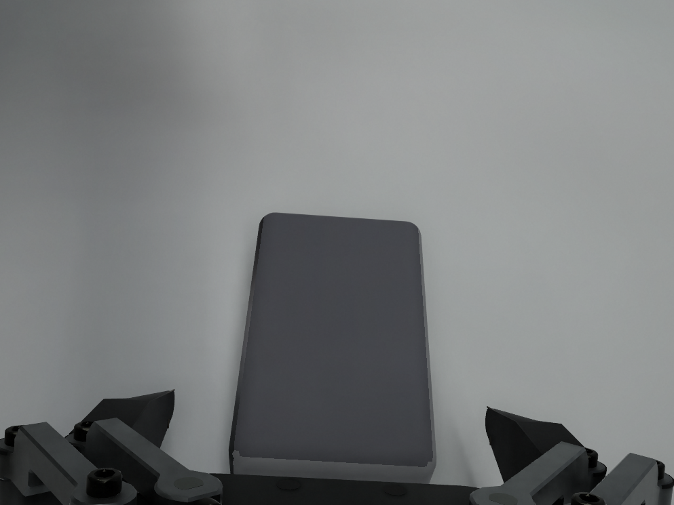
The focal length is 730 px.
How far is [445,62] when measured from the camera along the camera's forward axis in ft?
1.314

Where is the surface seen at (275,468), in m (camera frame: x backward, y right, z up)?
(-0.205, -0.017, -0.061)

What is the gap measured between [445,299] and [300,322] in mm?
78

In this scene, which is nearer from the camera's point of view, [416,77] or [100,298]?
[100,298]

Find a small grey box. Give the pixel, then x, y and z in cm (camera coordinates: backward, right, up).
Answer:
[331,344], at (-22.9, -0.2, -2.9)

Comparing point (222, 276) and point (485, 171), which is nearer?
point (222, 276)

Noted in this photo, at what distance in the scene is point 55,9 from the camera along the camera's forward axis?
16.07 inches

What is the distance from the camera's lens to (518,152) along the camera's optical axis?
0.354m

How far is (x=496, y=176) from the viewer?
341 mm

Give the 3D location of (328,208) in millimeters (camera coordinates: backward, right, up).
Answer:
(-319, -4, 19)

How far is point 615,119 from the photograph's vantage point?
0.377 m

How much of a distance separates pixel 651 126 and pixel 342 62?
16.4 centimetres

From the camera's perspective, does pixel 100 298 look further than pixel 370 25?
No

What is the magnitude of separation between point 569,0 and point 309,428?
1.172ft

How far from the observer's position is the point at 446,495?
13.7 cm

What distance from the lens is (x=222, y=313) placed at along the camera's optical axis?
27.7 centimetres

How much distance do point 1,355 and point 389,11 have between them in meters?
0.291

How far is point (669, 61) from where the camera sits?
0.417 meters
